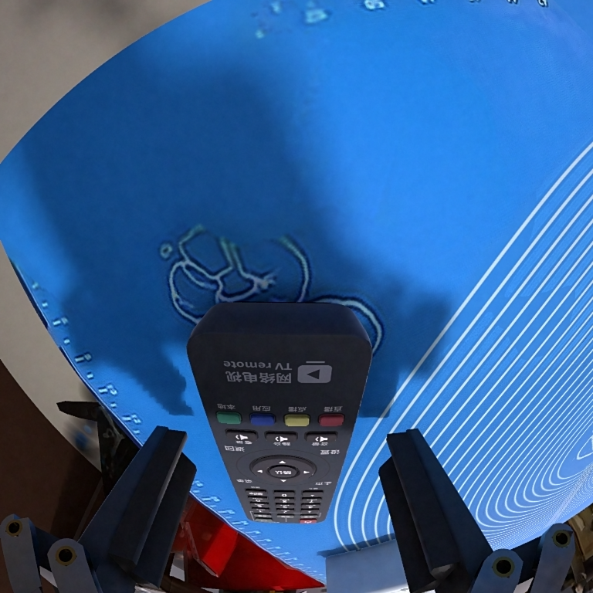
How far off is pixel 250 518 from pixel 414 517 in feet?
0.410

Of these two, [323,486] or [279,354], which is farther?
[323,486]

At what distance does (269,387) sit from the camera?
79mm

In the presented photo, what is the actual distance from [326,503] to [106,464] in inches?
27.57

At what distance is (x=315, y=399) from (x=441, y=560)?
57mm

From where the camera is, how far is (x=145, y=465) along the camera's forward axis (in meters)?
0.078

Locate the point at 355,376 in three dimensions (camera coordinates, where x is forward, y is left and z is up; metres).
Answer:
(0.077, -0.015, -0.021)

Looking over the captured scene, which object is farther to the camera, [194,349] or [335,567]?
[335,567]

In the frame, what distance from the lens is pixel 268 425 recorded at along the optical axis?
3.42 inches

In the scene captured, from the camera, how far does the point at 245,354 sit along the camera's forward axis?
0.238 feet

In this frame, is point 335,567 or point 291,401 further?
point 335,567

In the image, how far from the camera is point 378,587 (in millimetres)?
152

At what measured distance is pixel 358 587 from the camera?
6.26 inches

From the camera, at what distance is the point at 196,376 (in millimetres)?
77

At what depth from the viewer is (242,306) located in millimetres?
79

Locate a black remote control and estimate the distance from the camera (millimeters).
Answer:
(276,440), 92 millimeters

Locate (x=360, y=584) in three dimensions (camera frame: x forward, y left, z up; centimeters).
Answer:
(16.0, -5.1, -22.8)

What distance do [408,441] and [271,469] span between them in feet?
0.171
